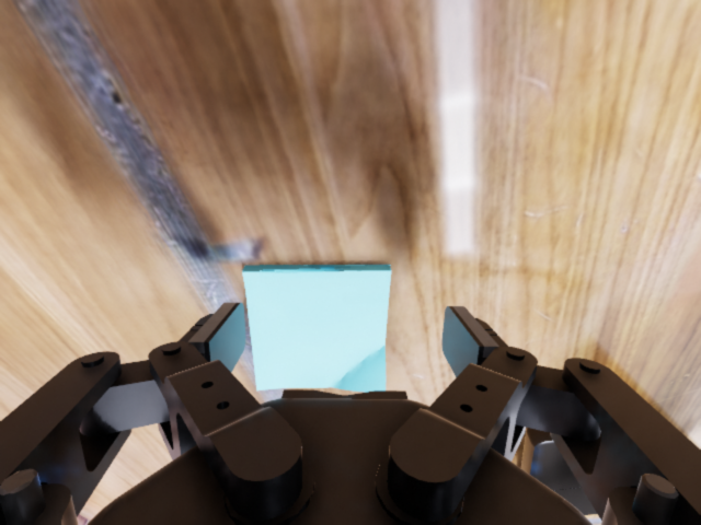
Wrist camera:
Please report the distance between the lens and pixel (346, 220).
16.5 cm
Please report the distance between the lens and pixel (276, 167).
14.9 cm
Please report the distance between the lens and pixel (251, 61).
12.6 cm
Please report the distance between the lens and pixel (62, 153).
14.4 cm
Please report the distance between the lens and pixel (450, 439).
5.9 cm
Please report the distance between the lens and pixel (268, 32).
12.1 cm
